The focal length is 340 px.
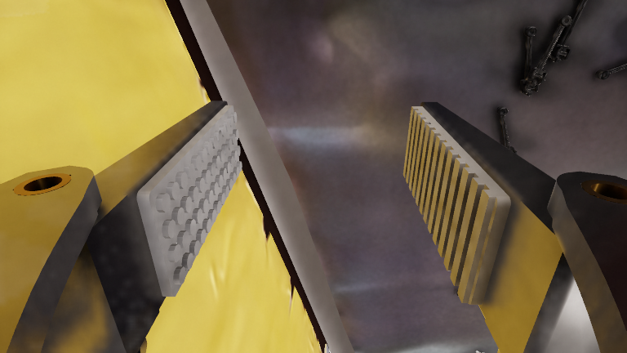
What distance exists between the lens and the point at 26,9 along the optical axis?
0.471ft

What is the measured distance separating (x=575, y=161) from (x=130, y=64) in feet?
1.158

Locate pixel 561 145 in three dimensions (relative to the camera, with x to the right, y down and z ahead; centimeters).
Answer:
(21.1, -2.6, 29.4)

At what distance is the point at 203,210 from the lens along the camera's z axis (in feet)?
0.243

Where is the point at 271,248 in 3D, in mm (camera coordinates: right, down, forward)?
(-44, 75, 357)

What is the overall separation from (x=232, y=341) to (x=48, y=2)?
217 mm

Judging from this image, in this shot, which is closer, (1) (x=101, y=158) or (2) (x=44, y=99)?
(2) (x=44, y=99)

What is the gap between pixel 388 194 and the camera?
322 millimetres

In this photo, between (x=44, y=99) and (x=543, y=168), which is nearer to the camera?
(x=44, y=99)

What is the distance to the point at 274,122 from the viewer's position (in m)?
0.295

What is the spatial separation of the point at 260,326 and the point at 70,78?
22.1cm

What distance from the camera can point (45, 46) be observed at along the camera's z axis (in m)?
0.148

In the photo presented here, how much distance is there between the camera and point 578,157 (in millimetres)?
298

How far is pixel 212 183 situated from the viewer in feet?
0.268

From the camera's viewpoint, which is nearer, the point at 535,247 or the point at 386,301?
the point at 535,247

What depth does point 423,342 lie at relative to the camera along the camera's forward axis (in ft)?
1.347

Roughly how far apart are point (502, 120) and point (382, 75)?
106 millimetres
